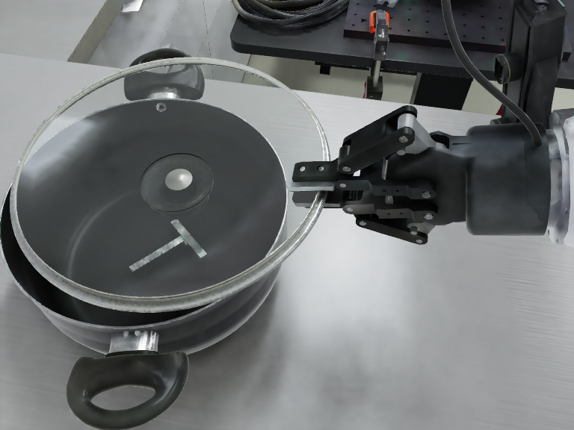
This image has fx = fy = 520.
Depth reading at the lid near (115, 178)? Approx. 42.2 cm
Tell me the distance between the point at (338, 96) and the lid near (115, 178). Approx. 34.1 cm
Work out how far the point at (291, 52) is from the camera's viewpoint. Approx. 72.1 cm
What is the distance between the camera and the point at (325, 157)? Approx. 40.0 cm
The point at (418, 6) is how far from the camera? Approx. 75.2 cm
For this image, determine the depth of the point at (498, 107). Approx. 196.7 cm
